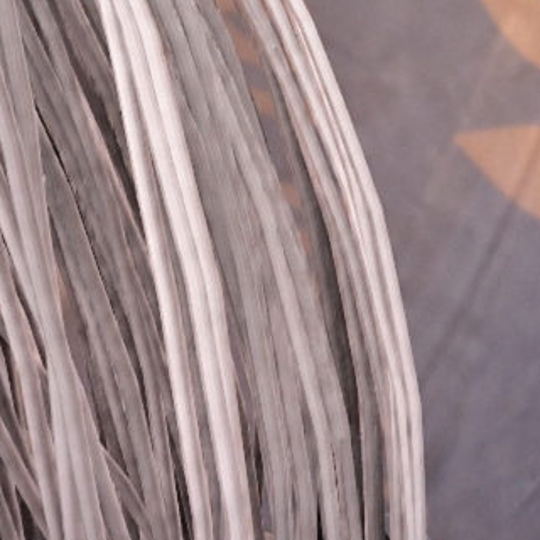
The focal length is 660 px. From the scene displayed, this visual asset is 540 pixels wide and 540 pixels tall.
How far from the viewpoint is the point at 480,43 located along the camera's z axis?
171 mm

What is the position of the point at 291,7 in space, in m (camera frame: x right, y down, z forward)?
(0.003, -0.026, 0.063)

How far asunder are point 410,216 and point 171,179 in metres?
0.134

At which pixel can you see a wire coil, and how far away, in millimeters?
(201, 166), 51 millimeters

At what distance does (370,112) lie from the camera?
0.168m

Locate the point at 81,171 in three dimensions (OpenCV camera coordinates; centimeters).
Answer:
(-1.8, -0.9, 6.2)

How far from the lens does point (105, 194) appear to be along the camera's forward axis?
0.204ft

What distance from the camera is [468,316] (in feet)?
0.592

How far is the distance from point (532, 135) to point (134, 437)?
15.7 cm

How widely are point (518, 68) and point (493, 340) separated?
77 mm

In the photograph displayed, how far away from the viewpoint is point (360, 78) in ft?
0.547

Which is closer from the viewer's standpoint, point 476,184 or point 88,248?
point 88,248

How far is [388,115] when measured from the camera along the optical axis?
16.9 centimetres

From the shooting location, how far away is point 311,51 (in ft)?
0.209

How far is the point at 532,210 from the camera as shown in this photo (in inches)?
7.10

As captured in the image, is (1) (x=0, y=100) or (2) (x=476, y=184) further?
(2) (x=476, y=184)

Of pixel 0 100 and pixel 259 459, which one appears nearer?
pixel 0 100

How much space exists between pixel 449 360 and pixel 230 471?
0.143 meters
